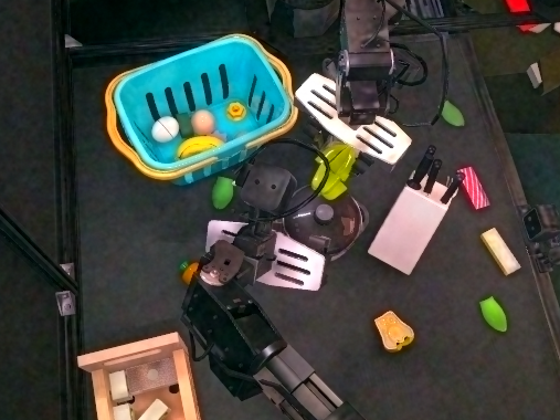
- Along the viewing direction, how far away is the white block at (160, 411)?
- 817mm
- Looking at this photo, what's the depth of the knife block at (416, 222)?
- 881mm
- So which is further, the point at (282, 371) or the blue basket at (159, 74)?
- The blue basket at (159, 74)
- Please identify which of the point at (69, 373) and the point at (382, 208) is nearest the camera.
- The point at (69, 373)
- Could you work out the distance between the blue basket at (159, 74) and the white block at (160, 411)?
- 499mm
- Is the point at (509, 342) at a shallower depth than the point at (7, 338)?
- No
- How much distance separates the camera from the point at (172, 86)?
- 979mm
